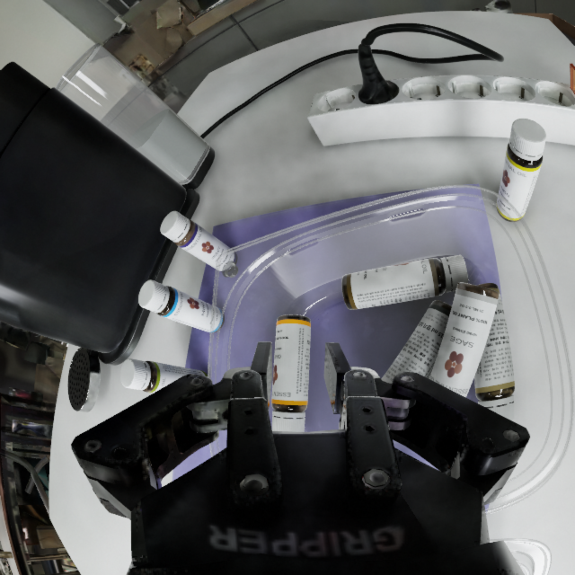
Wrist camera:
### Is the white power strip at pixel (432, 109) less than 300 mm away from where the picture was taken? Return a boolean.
true

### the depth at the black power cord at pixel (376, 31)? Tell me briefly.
Somewhere near 134 mm.

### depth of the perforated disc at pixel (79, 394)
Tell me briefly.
Maybe 280 mm.

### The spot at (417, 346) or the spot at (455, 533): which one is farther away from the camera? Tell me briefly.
The spot at (417, 346) lies farther out.

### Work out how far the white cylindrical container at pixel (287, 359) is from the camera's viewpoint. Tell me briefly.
Looks like 172 mm.

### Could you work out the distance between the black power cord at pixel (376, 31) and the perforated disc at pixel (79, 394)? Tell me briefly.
Estimated: 489 mm.

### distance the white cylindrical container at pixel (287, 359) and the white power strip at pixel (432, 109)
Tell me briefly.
About 227 mm, straight-line.

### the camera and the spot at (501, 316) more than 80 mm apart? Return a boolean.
true

